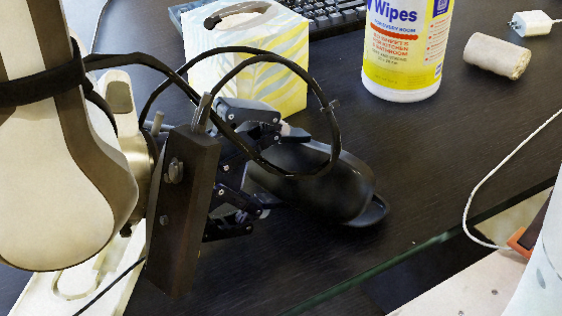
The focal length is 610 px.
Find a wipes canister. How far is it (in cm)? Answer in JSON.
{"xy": [395, 17], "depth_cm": 74.3}
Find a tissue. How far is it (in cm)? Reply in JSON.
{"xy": [230, 21], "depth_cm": 72.9}
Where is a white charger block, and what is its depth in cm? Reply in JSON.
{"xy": [532, 20], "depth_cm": 93.5}
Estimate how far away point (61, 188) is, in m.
0.33
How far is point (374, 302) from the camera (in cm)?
144.5
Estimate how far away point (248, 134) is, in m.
0.59
